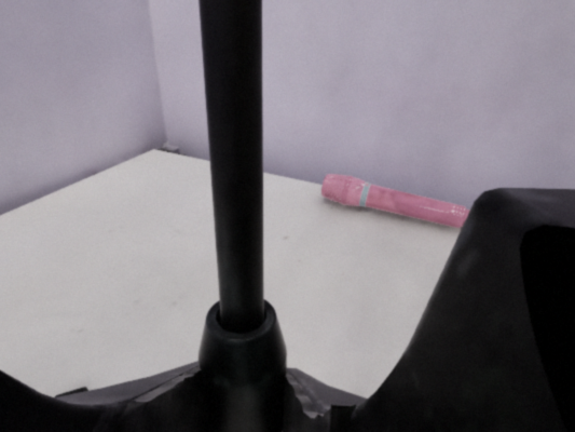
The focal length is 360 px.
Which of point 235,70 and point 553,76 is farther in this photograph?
point 553,76

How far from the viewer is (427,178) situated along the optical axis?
1.991 feet

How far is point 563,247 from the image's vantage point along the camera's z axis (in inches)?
0.83

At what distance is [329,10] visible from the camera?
547mm

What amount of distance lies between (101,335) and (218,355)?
0.288 metres

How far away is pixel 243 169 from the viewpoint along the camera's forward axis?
0.233ft

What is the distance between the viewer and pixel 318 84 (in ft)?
1.983

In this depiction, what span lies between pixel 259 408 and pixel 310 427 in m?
0.043

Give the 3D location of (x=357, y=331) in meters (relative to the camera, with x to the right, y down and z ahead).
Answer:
(0.066, 0.109, 0.340)

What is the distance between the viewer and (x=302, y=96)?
2.049 feet

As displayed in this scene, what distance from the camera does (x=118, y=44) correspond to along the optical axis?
0.612 m

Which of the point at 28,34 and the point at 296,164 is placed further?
the point at 296,164

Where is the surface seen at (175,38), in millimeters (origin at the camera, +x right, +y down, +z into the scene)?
(-214, -338, 667)

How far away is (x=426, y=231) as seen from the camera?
50.2 centimetres

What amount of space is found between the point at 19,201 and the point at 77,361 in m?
0.348

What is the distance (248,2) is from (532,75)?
567mm

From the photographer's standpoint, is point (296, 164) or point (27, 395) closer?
point (27, 395)
